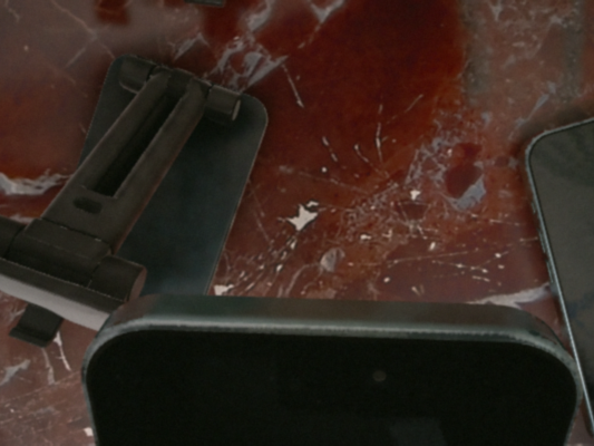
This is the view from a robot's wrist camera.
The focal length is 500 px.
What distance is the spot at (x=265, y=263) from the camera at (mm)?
228 mm from the camera.
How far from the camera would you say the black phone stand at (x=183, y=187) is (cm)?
Looks like 21.6 cm.
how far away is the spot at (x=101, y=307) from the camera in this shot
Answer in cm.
Looks like 12.8 cm.
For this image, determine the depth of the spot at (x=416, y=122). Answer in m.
Looks like 0.223 m.
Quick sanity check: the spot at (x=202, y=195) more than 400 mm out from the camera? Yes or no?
no
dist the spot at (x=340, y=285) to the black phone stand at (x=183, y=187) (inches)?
Just about 3.3 in.
